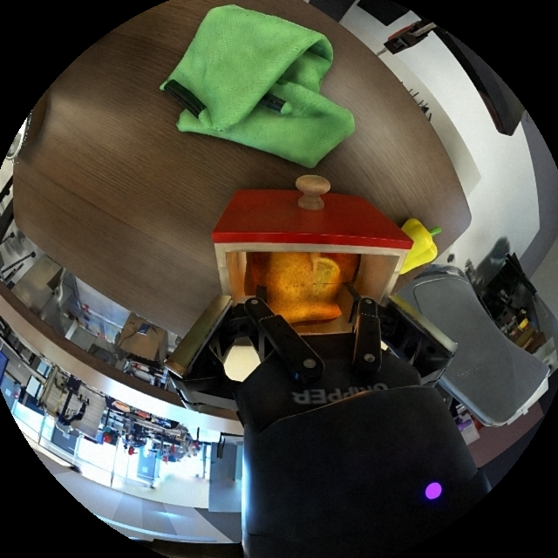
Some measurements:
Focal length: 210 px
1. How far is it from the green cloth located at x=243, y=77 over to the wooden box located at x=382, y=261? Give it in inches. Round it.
6
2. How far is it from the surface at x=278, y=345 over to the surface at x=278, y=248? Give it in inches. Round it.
2
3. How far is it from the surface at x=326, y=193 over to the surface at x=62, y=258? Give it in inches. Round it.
16
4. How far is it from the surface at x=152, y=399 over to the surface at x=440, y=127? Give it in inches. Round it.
54
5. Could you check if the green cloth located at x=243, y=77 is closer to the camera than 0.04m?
No
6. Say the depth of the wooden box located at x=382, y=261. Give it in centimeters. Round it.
13
